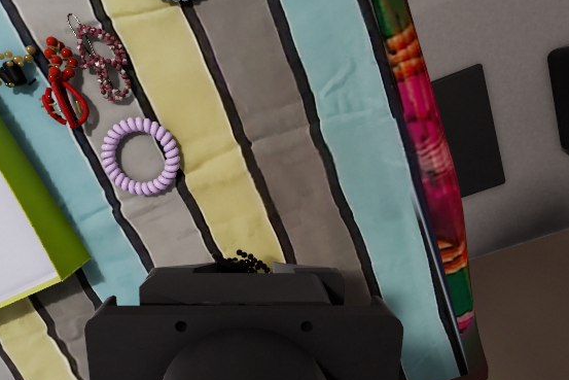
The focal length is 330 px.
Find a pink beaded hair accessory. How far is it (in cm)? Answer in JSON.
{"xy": [109, 39], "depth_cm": 21.0}
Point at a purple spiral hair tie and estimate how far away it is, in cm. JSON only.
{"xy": [109, 161], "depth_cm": 22.6}
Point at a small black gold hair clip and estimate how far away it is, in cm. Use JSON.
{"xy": [14, 70], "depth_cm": 21.2}
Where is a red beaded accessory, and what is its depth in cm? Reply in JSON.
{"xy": [55, 76], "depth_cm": 20.6}
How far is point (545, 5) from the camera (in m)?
0.473
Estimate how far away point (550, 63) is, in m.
0.485
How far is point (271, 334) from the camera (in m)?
0.102
